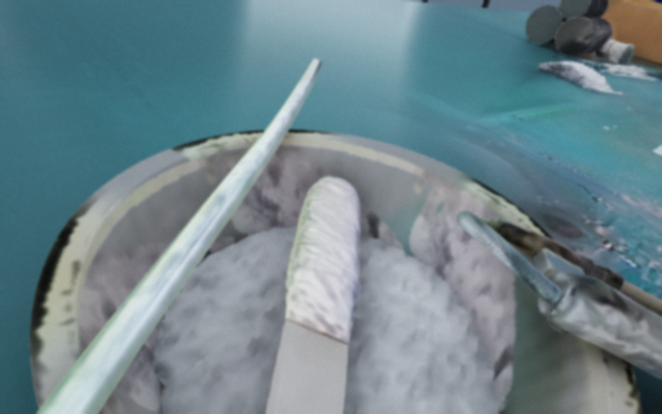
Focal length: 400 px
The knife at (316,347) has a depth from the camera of 0.09 metres.
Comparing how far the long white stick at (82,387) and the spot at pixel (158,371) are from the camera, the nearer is the long white stick at (82,387).
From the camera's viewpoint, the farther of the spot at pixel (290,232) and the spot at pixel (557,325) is the spot at pixel (290,232).
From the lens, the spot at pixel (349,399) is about 0.10 metres away.
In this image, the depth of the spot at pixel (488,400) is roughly 0.11 metres.
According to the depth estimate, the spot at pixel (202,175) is 0.13 metres from the camera.
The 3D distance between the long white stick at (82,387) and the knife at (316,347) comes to 0.05 metres.
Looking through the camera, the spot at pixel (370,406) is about 0.10 metres away.
